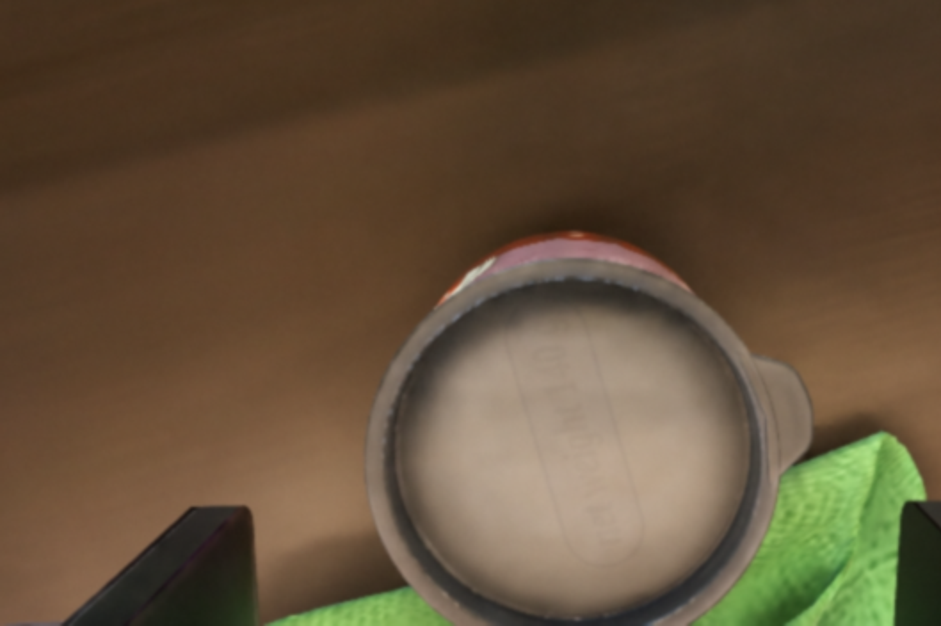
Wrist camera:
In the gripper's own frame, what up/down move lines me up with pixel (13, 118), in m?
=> up 0.063 m
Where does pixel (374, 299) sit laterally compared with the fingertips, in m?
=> left 0.042 m
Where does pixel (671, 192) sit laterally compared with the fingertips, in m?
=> right 0.020 m
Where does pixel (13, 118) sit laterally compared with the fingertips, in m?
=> left 0.115 m
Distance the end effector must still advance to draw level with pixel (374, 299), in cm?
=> about 6.5 cm
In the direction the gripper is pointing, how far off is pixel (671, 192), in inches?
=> about 2.6 in
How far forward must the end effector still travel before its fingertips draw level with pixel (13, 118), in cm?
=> about 6.4 cm
